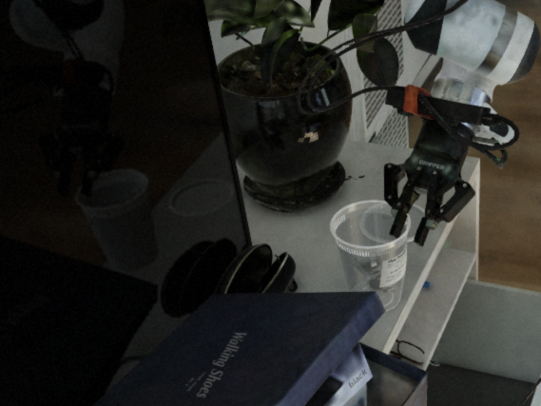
Input: checking depth order, the spot at (435, 107) or the brown spectacles @ (407, 347) nearer the camera?
Output: The spot at (435, 107) is closest.
Input: distance from camera to the dark blue box @ (209, 390)? Use m.
Output: I'd say 1.1 m.
Input: What's the camera's distance to the plant @ (257, 93)? Use m.
Output: 1.6 m, roughly.
